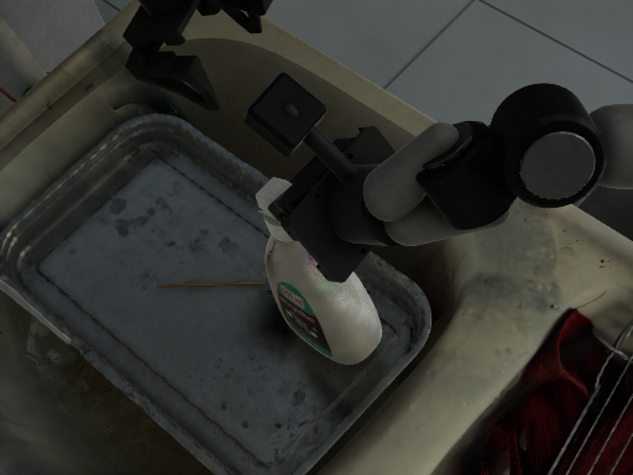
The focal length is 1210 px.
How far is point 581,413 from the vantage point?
1034 millimetres

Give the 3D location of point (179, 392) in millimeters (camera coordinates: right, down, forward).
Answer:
(-129, 146, 1142)

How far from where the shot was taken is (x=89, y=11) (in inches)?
92.27

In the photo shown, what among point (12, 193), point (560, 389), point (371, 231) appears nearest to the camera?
point (371, 231)

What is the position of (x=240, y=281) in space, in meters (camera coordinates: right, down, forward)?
(-0.075, 0.043, 1.198)

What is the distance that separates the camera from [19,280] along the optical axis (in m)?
1.240

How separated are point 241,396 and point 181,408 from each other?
5.9 cm

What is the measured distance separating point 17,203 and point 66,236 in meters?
0.060

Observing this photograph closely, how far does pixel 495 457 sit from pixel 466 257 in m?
0.201

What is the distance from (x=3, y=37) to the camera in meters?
1.956

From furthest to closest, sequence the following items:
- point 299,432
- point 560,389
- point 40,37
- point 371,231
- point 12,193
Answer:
point 40,37
point 12,193
point 299,432
point 560,389
point 371,231

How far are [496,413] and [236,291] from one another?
0.302 meters

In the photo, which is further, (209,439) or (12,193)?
(12,193)

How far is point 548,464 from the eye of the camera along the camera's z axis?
3.437 feet

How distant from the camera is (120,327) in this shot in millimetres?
1192

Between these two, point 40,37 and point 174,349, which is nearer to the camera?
point 174,349

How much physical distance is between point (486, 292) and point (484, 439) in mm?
138

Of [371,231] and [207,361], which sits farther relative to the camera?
[207,361]

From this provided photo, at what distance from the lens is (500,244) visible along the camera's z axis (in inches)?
43.43

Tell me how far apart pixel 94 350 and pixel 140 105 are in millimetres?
283

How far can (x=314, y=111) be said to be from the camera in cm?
83.1

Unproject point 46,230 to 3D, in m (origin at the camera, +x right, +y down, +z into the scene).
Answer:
(-0.283, -0.007, 1.270)

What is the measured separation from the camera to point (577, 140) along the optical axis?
732mm
